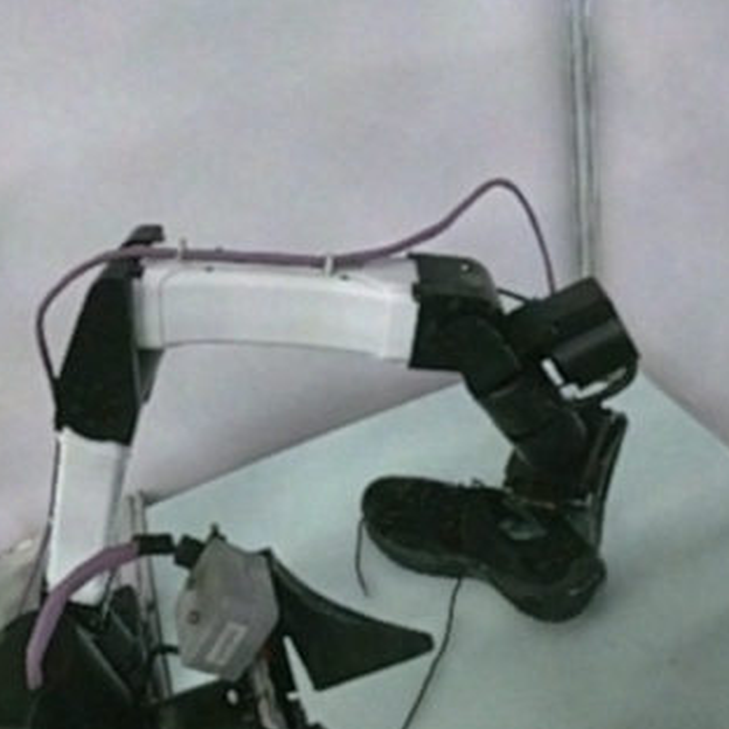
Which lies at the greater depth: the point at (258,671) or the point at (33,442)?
The point at (33,442) is further away.

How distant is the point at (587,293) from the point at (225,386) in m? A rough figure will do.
About 0.58 m.

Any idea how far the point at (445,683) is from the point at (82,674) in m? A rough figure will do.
Straight line: 0.42 m.

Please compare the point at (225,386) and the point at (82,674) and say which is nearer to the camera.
That would be the point at (82,674).

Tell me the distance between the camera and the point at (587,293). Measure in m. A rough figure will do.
0.45 m from the camera.

